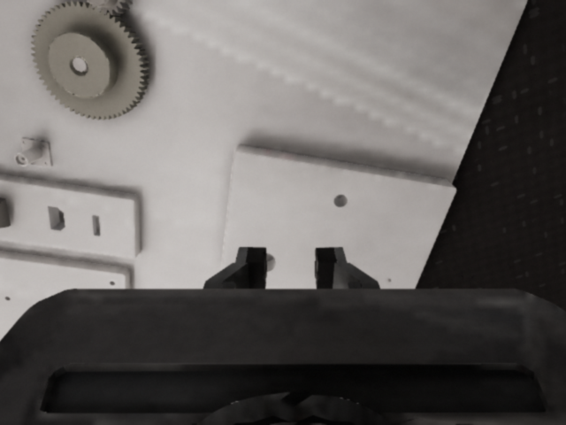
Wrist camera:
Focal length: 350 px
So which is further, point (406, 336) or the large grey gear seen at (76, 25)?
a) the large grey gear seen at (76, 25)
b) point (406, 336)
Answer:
a
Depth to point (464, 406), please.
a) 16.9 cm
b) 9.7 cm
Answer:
b
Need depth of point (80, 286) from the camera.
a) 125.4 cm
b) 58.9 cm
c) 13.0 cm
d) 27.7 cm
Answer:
d
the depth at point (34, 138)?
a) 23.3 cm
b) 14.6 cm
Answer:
a
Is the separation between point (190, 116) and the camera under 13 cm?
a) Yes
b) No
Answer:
b
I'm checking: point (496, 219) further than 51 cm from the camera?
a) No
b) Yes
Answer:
a
